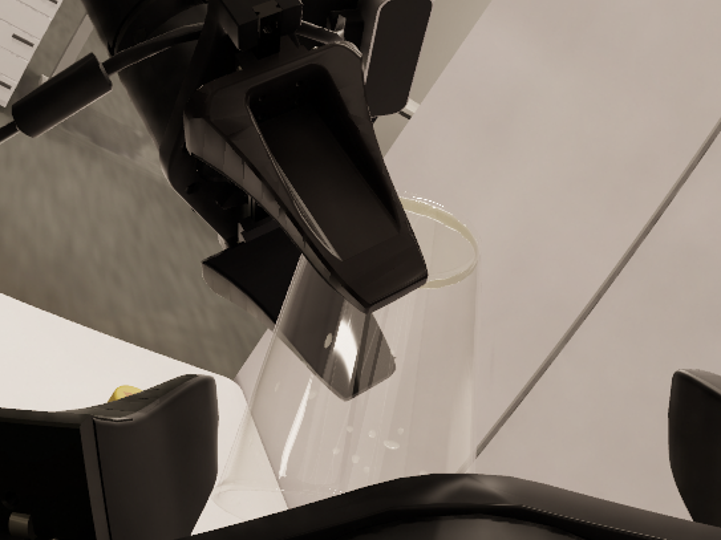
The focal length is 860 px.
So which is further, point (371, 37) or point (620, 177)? Point (620, 177) sits farther back.
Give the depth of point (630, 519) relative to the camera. Somewhere near 3.7 in.
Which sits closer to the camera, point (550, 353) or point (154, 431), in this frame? Should be point (154, 431).
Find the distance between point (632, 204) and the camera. I'd say 26.9 in.
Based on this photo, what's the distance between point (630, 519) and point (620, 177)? Straight line: 25.5 in.
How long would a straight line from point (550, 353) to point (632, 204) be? 5.6 in or so.
